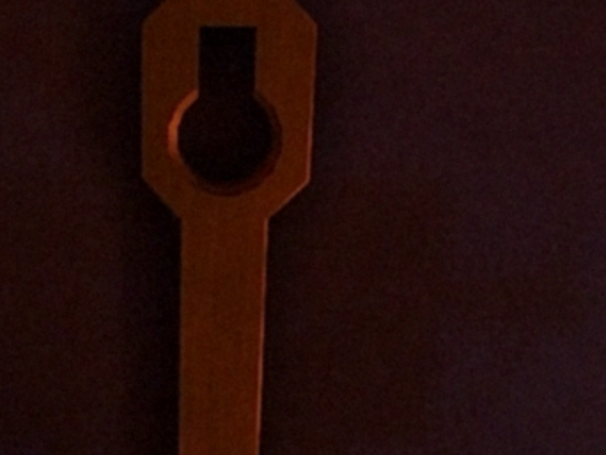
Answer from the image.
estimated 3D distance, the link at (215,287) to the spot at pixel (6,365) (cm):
2.6
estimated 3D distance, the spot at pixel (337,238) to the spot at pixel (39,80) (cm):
3.5
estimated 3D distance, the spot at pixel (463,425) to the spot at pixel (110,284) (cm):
4.3
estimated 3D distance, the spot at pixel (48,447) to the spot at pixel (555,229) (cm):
6.1
